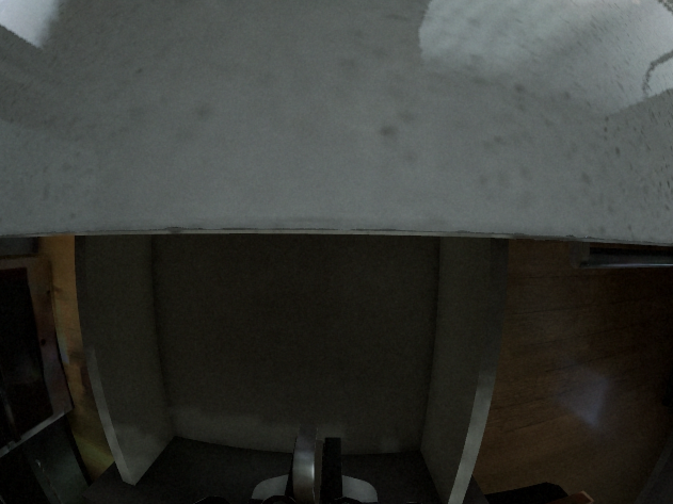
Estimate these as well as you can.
closest to lens, the surface at (273, 257) or the surface at (401, 204):
The surface at (401, 204).
the surface at (363, 318) camera range:
23 cm.
depth reading for the surface at (158, 321):
23 cm.
camera-nearest of the surface at (219, 278) and the surface at (275, 204):
The surface at (275, 204).
viewer distance to the surface at (278, 363):
23 cm.
